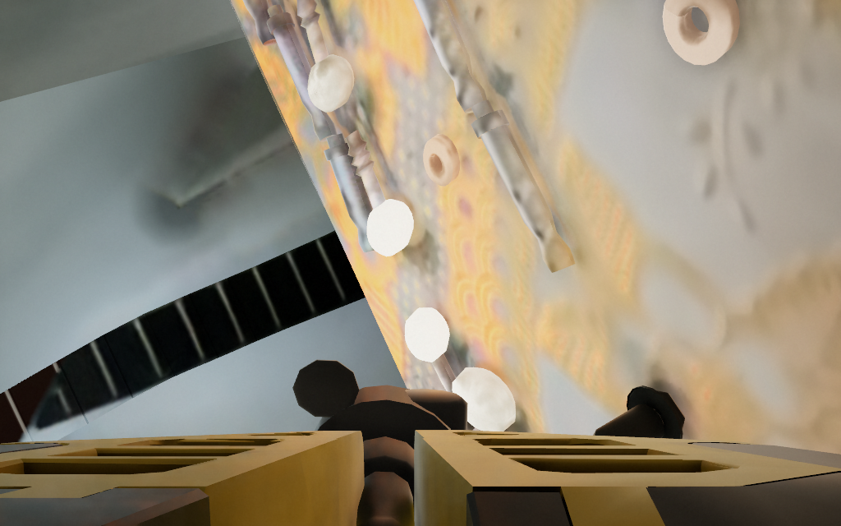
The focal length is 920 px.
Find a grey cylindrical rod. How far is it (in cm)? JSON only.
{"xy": [296, 66], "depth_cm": 25.4}
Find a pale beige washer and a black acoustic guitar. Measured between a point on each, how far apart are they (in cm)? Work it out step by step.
Pale beige washer: at (680, 16), depth ≈ 13.9 cm
Black acoustic guitar: at (133, 346), depth ≈ 61.5 cm
Gap in the image plane ≈ 24.9 cm
Depth gap = 61.5 - 13.9 = 47.6 cm
Distance = √(gap in the image plane² + depth gap²) = √(24.9² + 47.6²) = 53.7 cm
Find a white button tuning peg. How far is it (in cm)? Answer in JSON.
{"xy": [385, 227], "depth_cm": 23.6}
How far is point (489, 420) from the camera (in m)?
0.226
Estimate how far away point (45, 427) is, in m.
0.605
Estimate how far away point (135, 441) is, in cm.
7.2
